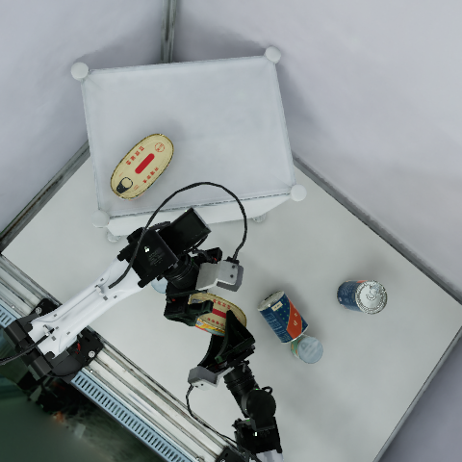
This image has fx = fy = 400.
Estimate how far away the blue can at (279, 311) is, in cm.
105.9
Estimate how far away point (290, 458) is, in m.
1.073
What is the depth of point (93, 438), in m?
1.030
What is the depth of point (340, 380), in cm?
111.2
